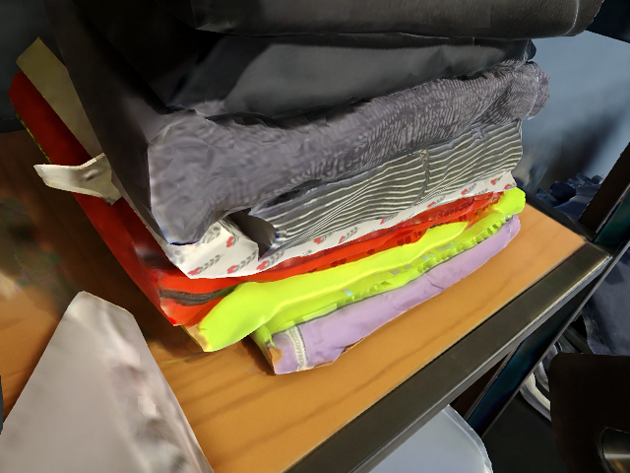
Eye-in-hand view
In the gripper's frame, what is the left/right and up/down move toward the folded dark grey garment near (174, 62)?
Left by 4 centimetres, then up by 7 centimetres.
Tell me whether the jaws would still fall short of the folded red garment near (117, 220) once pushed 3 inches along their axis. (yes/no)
Yes.
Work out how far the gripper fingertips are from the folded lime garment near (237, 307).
~13 centimetres.
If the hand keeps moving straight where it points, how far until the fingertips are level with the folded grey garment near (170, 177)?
~7 centimetres.
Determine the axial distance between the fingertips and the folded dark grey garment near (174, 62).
~8 centimetres.
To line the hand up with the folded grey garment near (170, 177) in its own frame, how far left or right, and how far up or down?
Left by 4 centimetres, then up by 4 centimetres.
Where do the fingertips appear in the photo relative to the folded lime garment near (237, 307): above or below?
Below.
